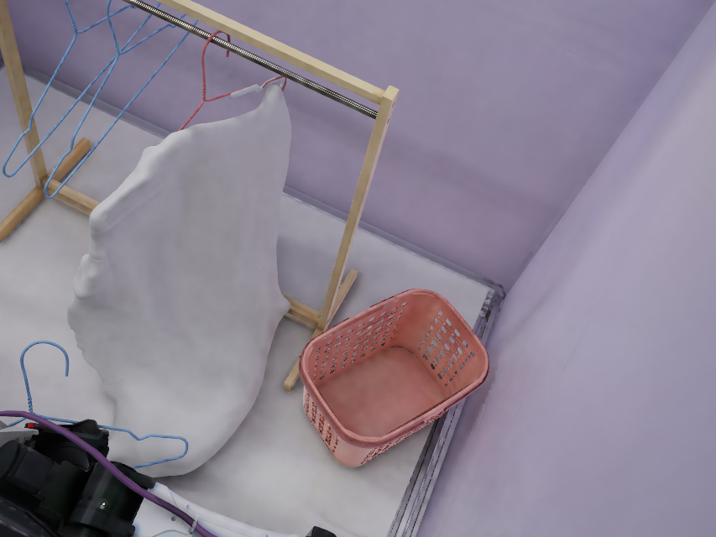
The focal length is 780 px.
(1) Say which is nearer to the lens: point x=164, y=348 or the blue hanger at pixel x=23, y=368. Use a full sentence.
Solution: Depth-wise, of point x=164, y=348 and the blue hanger at pixel x=23, y=368, the nearer is the blue hanger at pixel x=23, y=368.
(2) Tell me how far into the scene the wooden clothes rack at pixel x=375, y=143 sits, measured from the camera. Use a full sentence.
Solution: The wooden clothes rack at pixel x=375, y=143 lies at roughly 1.0 m from the camera.
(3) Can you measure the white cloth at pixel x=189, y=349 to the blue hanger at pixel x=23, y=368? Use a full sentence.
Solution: The straight-line distance between the white cloth at pixel x=189, y=349 and the blue hanger at pixel x=23, y=368 is 0.3 m.
